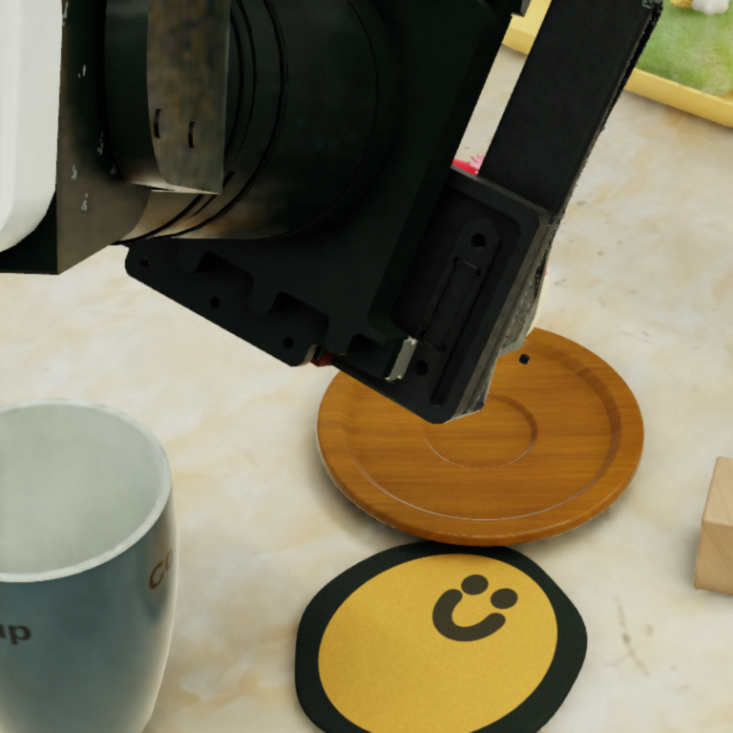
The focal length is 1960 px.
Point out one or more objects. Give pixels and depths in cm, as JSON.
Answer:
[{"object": "tray", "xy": [652, 85], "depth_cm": 80.1}]

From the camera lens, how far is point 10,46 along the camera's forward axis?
8.03 inches

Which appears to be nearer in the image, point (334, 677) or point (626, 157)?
point (334, 677)

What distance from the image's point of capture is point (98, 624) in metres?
0.499

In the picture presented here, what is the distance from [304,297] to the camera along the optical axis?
404mm

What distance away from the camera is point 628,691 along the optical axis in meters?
0.568

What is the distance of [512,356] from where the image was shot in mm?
672

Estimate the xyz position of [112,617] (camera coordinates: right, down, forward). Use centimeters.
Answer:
(-6.5, 6.4, 50.0)

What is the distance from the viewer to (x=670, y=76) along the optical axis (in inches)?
31.61

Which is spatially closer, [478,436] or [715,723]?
[715,723]

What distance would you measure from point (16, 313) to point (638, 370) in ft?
0.734

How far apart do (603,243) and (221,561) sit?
213mm

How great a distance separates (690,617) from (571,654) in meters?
0.042

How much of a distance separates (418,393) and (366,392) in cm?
24.5

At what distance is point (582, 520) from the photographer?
606 mm

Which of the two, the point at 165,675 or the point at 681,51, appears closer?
the point at 165,675

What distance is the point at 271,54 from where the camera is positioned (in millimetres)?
347

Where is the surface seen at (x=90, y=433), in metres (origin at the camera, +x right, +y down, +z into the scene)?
(-0.076, 0.019, 0.539)
